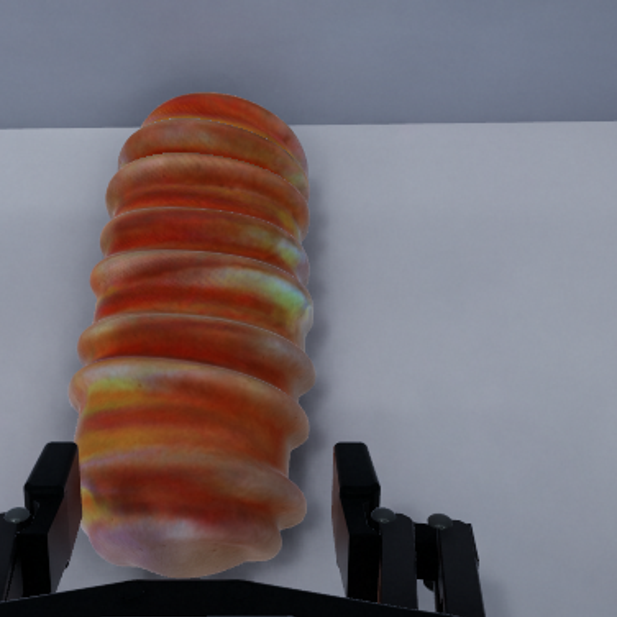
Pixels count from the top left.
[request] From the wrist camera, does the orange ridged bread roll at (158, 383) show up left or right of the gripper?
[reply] Hmm, left.
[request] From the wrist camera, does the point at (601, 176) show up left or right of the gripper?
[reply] Hmm, right.
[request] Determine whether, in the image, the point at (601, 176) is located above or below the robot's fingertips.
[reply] The point at (601, 176) appears above the robot's fingertips in the image.
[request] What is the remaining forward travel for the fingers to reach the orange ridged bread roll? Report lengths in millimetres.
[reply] 40 mm or so.
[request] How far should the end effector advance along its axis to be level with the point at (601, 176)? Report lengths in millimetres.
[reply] Roughly 136 mm.
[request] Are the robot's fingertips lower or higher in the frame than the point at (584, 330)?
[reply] The robot's fingertips are lower in the frame.
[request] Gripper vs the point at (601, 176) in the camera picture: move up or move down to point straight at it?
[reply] That's a move up.
